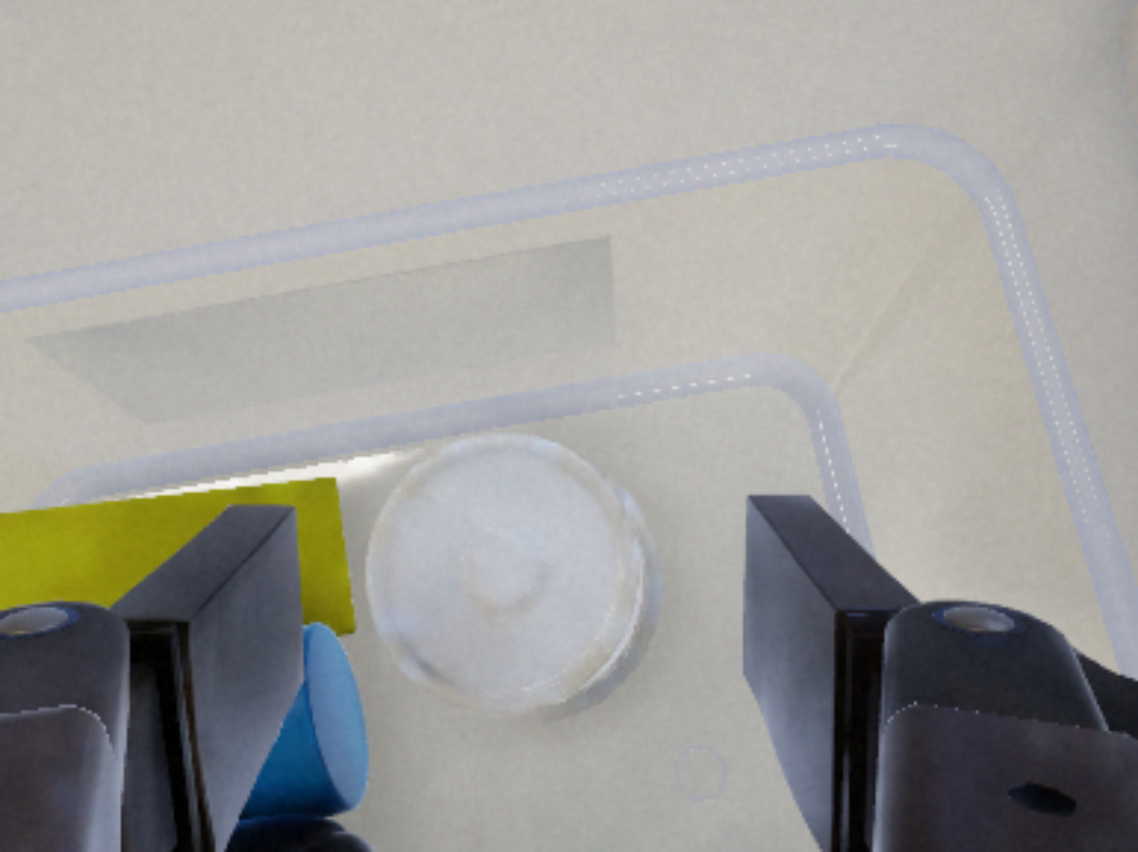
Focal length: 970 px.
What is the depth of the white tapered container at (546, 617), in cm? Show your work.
Actual size ≈ 3.7 cm
Edge pixels: (452, 703), (577, 454)
Apparent size = √((577 − 452)² + (703 − 454)²) = 279 px
Distance from the camera = focal length × actual size ÷ apparent size = 970 × 3.7 ÷ 279 = 12.9 cm
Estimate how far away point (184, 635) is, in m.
0.075
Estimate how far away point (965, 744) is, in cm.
4.3
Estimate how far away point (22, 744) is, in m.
0.043
